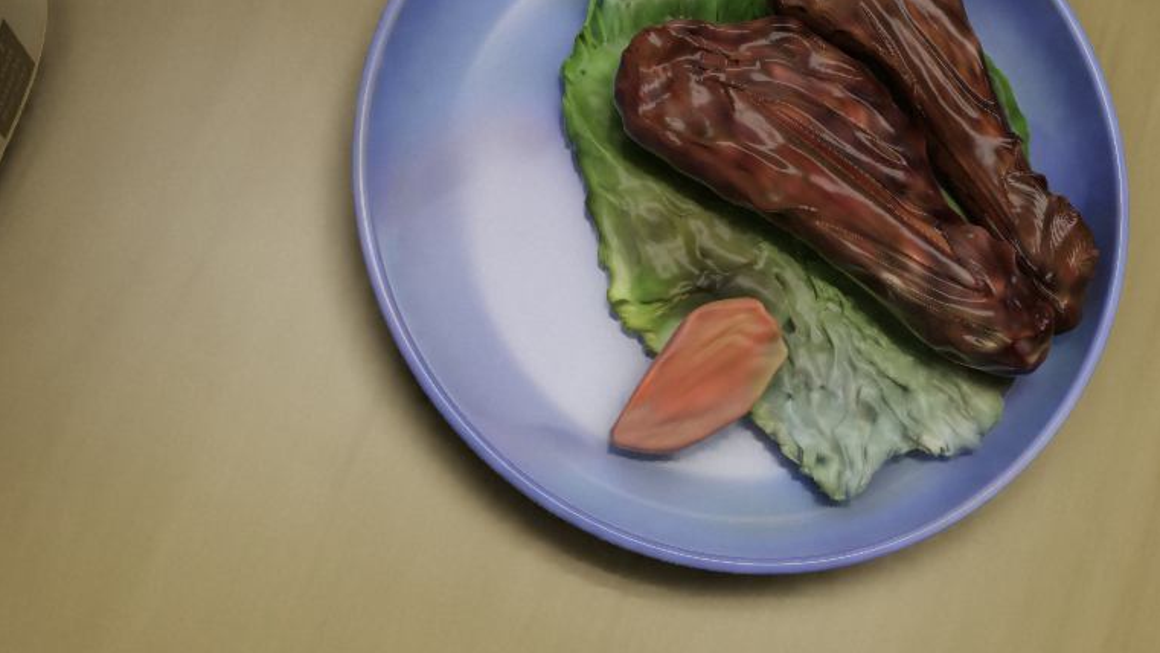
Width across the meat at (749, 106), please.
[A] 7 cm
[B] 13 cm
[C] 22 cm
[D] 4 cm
D
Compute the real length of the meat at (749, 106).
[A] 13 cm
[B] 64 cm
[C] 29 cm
A
